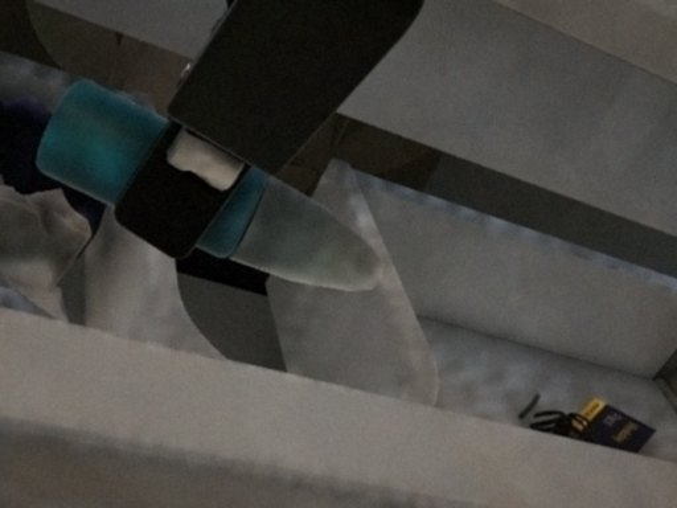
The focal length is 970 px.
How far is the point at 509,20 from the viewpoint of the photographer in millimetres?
438

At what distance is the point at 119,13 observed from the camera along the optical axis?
1.309 ft

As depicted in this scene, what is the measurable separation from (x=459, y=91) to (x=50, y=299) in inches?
8.13

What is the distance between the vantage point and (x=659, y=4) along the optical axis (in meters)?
0.421

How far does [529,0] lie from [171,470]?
343 mm

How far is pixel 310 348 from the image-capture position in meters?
0.466

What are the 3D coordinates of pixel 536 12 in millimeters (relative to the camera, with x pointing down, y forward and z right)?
(-102, 410, 84)

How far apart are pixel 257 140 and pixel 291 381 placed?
8.6 centimetres

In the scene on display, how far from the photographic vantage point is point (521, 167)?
484 millimetres

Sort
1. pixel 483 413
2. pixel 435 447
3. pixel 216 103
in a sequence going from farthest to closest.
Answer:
pixel 483 413 > pixel 216 103 > pixel 435 447

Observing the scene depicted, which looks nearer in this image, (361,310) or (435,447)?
(435,447)

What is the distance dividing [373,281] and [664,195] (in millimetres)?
302

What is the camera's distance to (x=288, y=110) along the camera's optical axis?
0.189 meters

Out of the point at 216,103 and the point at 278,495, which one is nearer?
the point at 278,495

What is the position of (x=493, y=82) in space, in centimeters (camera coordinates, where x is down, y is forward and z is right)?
(-8.0, 45.4, 7.3)

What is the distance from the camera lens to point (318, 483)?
4.38 inches

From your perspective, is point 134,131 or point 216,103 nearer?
point 216,103

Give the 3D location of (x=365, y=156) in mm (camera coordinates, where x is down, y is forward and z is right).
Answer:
(-102, 1016, 28)

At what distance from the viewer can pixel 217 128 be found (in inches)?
7.84

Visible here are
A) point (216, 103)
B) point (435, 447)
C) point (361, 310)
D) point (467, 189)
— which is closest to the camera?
point (435, 447)

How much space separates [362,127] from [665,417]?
492 mm

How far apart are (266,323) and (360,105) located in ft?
0.555

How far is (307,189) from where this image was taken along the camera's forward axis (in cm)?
102.4
